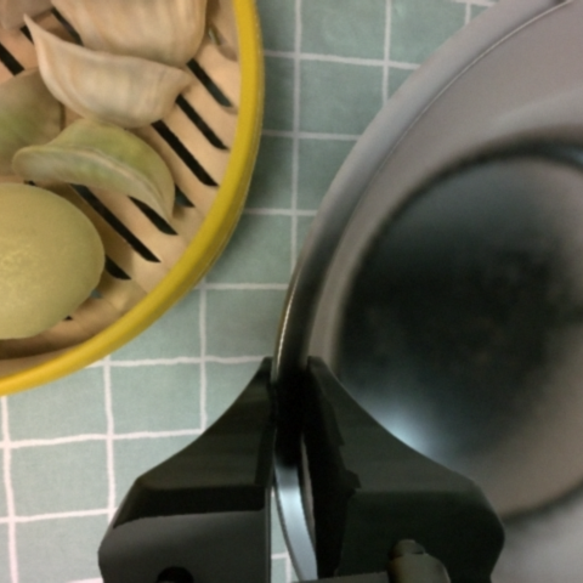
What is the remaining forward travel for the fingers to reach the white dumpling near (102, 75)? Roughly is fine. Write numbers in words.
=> four centimetres
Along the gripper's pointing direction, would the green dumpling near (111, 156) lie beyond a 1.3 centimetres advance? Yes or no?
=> yes
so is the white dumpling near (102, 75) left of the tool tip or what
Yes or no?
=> yes
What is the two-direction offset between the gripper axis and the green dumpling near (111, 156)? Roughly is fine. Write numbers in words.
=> left six centimetres, then up seven centimetres
